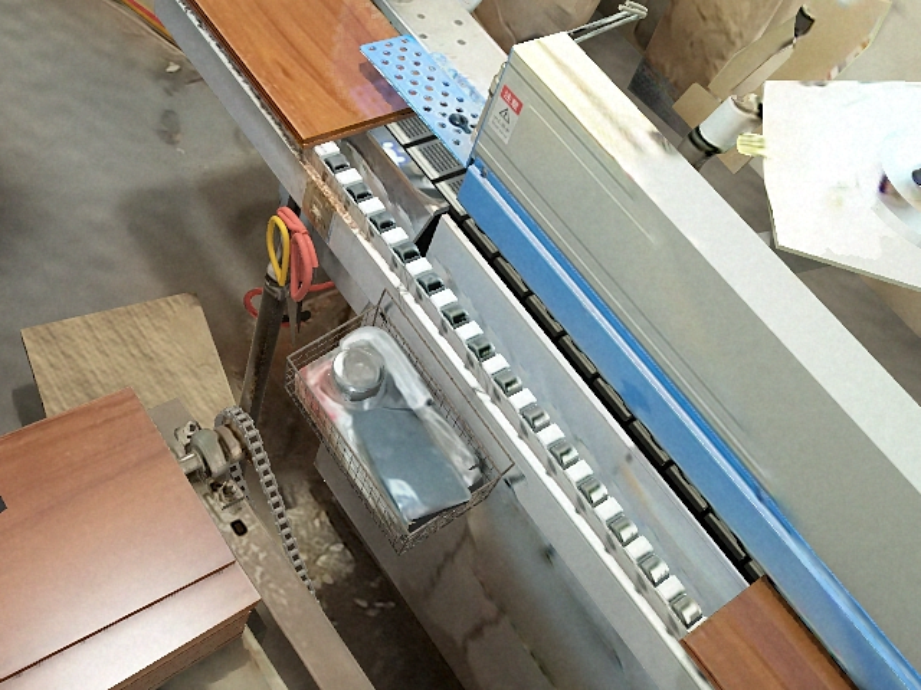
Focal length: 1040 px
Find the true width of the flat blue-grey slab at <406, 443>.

approximately 3.2 in

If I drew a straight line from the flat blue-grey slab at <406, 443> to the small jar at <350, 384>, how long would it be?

approximately 3.7 in

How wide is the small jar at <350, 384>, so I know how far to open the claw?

approximately 2.5 in

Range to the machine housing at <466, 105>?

approximately 50.2 in

